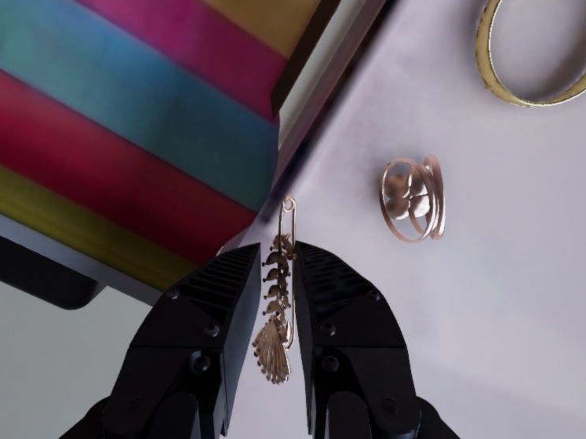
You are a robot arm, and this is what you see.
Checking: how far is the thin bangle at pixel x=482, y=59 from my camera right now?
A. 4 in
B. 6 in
B. 6 in
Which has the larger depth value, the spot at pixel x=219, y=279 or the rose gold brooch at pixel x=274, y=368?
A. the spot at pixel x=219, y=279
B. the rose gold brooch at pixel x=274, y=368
B. the rose gold brooch at pixel x=274, y=368
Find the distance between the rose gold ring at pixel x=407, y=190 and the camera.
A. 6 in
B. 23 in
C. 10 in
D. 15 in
A. 6 in
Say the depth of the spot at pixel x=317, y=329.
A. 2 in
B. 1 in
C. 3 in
C. 3 in
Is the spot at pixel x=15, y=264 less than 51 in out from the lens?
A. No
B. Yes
B. Yes
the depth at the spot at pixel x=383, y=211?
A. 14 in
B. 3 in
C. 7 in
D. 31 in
C. 7 in
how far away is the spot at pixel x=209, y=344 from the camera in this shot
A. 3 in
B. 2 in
A. 3 in
